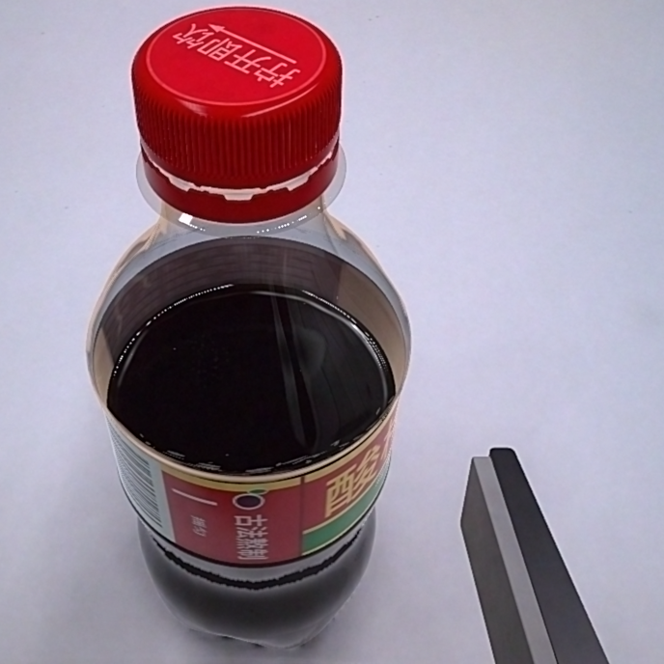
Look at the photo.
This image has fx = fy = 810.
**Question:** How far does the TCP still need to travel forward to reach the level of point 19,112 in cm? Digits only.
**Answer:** 26.2

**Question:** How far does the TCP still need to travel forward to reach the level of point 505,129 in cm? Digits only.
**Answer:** 24.6

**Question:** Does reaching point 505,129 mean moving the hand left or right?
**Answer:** right

